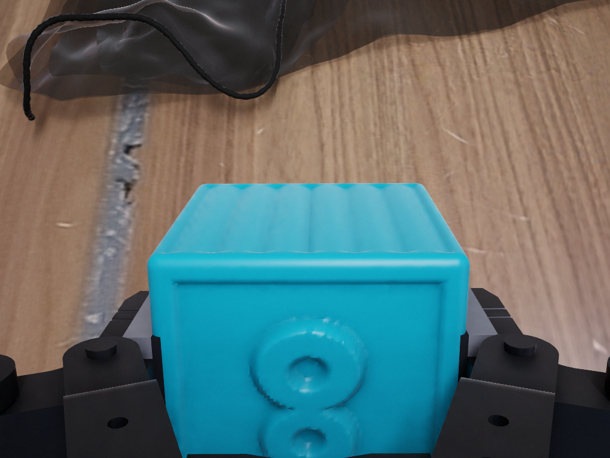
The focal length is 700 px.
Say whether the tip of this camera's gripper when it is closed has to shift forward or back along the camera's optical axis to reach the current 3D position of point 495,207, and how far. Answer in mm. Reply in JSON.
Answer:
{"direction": "forward", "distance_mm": 183}

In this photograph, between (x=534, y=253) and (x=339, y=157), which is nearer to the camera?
(x=534, y=253)

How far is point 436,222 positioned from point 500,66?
27.4cm

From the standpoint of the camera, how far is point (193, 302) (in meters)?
0.119

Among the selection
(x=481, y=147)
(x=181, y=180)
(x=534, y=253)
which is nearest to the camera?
(x=534, y=253)

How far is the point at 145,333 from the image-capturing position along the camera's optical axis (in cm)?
12.2

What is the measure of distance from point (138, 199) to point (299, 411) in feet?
0.907

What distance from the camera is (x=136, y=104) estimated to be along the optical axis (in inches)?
16.43

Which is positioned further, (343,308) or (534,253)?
(534,253)

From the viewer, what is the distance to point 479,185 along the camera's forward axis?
0.345m

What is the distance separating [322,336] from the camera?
118mm

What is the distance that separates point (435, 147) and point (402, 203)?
223 millimetres

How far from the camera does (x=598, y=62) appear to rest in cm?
37.2

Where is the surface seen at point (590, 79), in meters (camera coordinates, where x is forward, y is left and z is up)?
(0.367, -0.149, 0.078)

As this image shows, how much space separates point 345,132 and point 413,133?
3.7 cm

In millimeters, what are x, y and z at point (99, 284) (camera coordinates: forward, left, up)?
(356, 104, -28)

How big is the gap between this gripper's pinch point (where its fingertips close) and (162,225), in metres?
0.227

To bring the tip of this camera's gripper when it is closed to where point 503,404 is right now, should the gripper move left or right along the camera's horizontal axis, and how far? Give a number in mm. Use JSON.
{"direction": "right", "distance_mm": 23}

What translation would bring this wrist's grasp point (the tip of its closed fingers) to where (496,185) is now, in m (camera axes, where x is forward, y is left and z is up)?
(0.189, -0.092, 0.040)

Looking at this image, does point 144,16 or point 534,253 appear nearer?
point 534,253

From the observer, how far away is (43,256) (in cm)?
37.1

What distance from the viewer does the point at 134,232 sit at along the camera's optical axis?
0.369 metres

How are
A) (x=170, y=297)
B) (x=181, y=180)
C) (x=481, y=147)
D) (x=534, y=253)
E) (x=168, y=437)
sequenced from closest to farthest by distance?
(x=168, y=437) < (x=170, y=297) < (x=534, y=253) < (x=481, y=147) < (x=181, y=180)

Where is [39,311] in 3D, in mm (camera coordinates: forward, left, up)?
(354, 134, -42)

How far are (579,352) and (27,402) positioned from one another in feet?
0.805

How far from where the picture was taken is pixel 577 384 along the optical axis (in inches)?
4.38

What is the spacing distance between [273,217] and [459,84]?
26.9 centimetres
